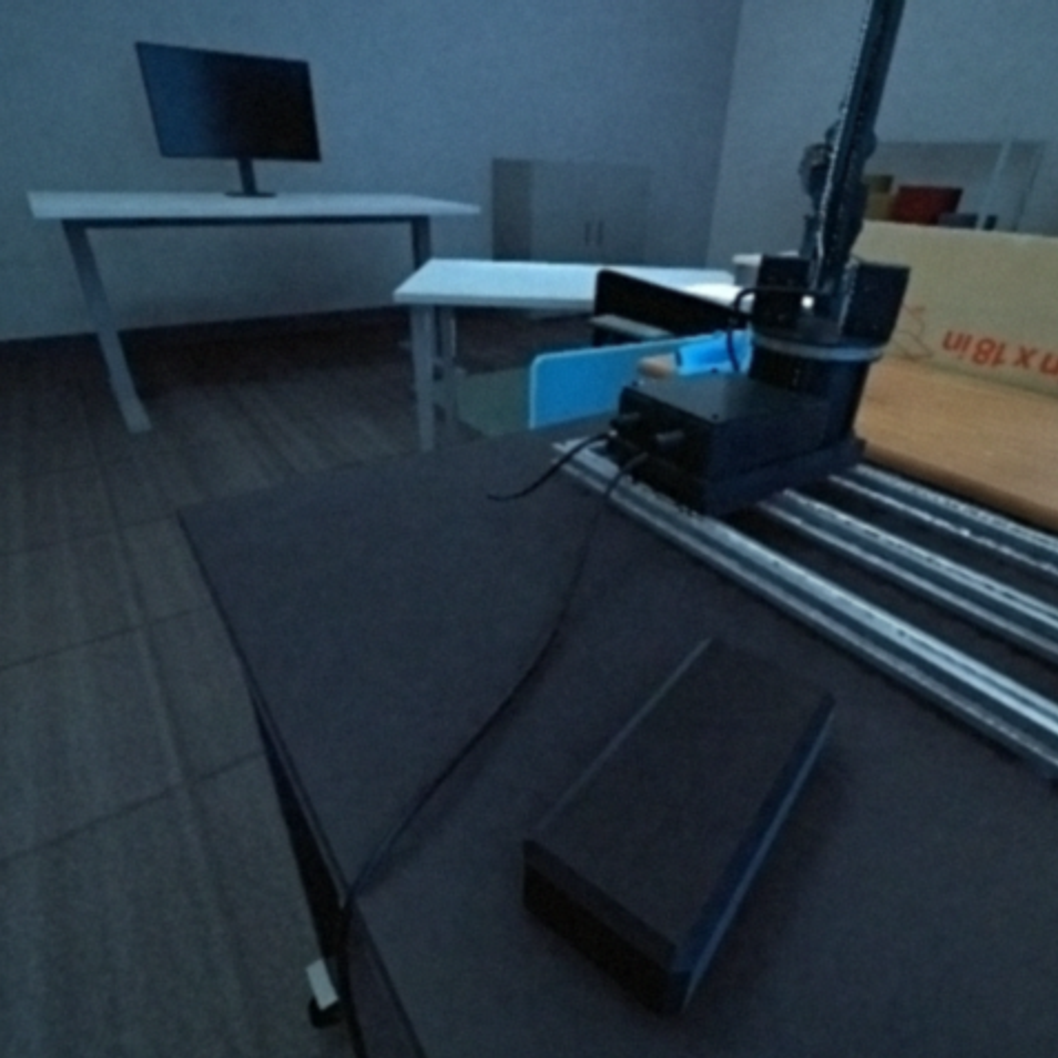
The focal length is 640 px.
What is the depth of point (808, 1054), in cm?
18.7
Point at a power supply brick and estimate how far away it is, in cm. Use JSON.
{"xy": [622, 877], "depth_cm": 19.4}
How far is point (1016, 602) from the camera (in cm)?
34.6
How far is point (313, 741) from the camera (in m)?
0.278
